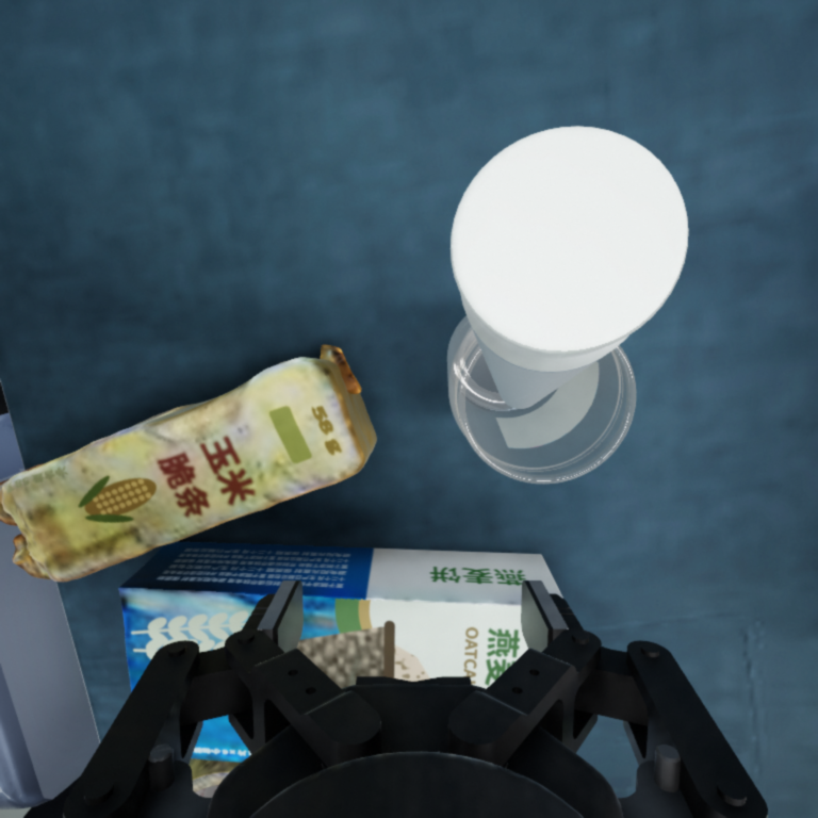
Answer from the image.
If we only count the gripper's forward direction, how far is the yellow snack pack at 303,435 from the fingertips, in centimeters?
2.4 cm.
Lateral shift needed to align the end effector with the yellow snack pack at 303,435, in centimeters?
Left 4.7 cm.
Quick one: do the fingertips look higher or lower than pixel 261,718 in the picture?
Higher.
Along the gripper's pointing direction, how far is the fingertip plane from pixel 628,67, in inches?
1.9 in.
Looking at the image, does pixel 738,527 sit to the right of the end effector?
Yes.
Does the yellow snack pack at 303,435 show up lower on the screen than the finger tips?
No.
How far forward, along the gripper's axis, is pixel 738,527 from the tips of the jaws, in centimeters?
6.5 cm.
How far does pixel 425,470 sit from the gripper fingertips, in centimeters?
8.1 cm.
